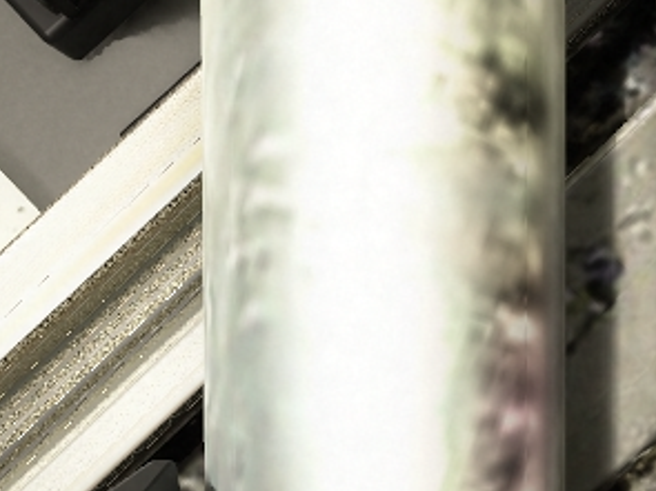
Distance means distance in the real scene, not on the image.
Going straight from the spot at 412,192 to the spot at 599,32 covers 8.4 centimetres.
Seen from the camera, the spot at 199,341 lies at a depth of 15.4 centimetres.
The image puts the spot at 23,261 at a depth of 15.8 centimetres.
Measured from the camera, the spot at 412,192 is 9.7 centimetres away.
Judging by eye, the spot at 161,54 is 105.8 centimetres from the camera.
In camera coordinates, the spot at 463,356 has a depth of 9.7 centimetres.
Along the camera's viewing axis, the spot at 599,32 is 16.1 centimetres out.
